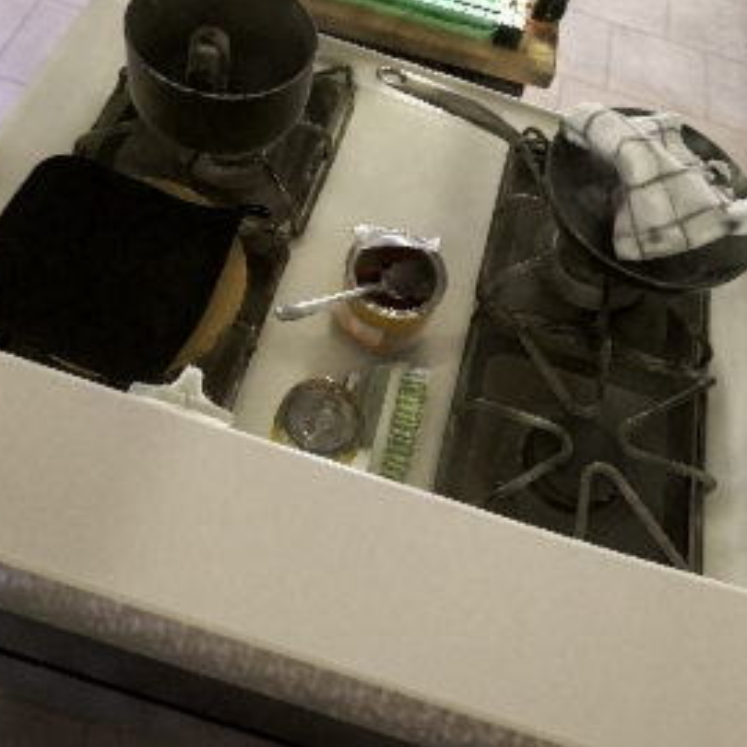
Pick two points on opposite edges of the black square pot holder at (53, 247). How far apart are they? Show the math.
Actual span: about 18.2 cm
Edges: (16, 193), (203, 318)
Span in pixels = sqrt((203 - 16)^2 + (318 - 193)^2) = 225 px
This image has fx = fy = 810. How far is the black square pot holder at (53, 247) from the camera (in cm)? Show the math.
Distance = focal length * actual span / span in pixels = 810 * 18.2 / 225 = 65.5 cm
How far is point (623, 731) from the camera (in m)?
0.31
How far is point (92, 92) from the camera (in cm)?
78.5
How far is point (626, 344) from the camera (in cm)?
76.1
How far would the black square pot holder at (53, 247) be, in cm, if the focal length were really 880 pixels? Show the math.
Distance = focal length * actual span / span in pixels = 880 * 18.2 / 225 = 71.2 cm
